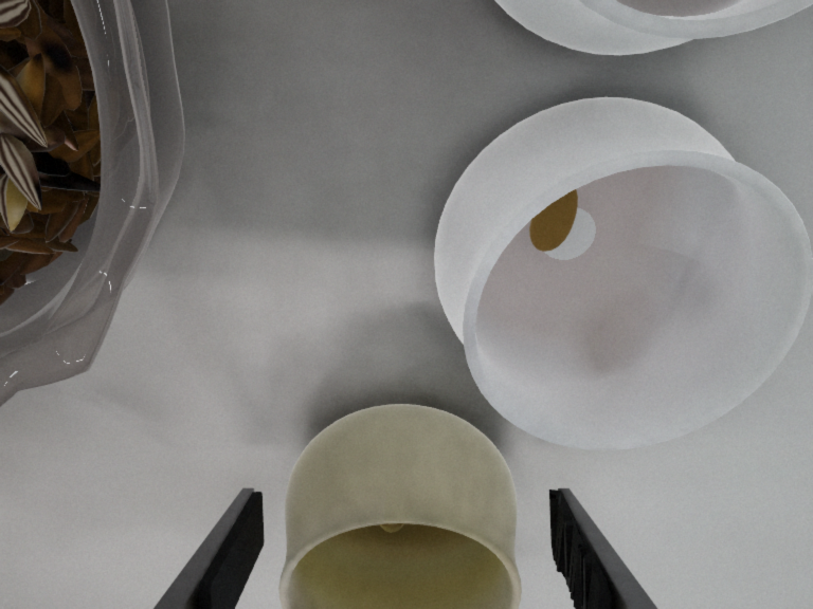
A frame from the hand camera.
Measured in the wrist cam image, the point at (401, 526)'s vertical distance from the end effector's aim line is 0.5 inches down.
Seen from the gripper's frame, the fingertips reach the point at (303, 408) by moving 1.4 inches to the left, 1.3 inches up and 0.6 inches forward.
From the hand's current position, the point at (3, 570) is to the left.
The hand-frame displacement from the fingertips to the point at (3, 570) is 6.9 inches to the left, 2.0 inches down and 1.8 inches forward.
